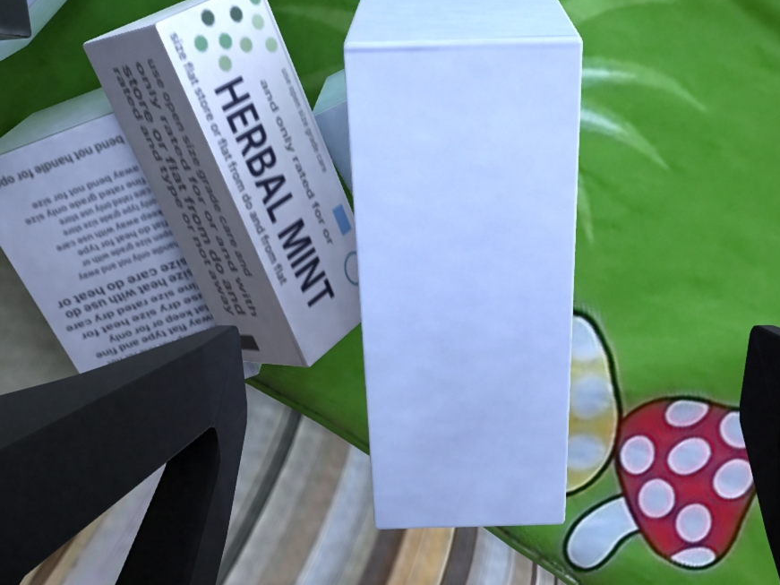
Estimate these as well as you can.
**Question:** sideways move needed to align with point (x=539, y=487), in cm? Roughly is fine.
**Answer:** right 1

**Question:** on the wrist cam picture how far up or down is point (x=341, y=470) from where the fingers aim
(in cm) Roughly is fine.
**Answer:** down 10

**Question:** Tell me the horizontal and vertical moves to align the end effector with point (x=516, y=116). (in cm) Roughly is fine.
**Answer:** right 0, up 3

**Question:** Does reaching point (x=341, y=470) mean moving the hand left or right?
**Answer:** left

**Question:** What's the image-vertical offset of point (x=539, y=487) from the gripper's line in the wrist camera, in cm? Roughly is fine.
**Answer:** down 4

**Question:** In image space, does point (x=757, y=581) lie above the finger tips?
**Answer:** no

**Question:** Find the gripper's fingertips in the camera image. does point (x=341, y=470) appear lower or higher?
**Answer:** lower

